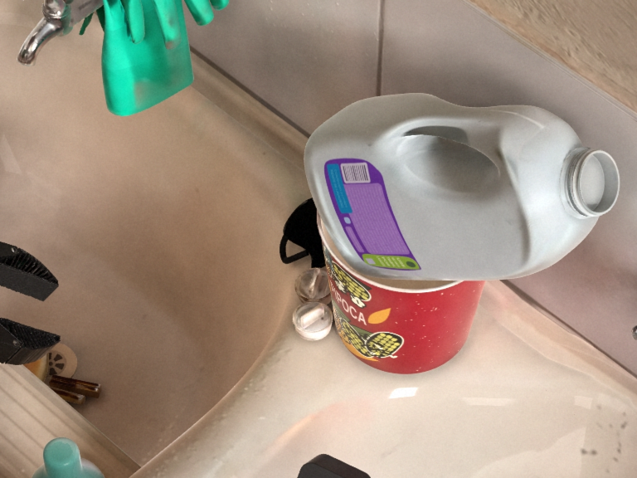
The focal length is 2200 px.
Is the clear cap at pixel (308,318)'s width under 0.08 meters?
a. Yes
b. No
Answer: a
Would the plastic jug make it through a 0.07 meters-wide passage?
a. No
b. Yes
Answer: a
For this image, determine the depth of the dark brown bar at pixel (68,392).
a. 2.28 meters
b. 1.23 meters
Answer: a
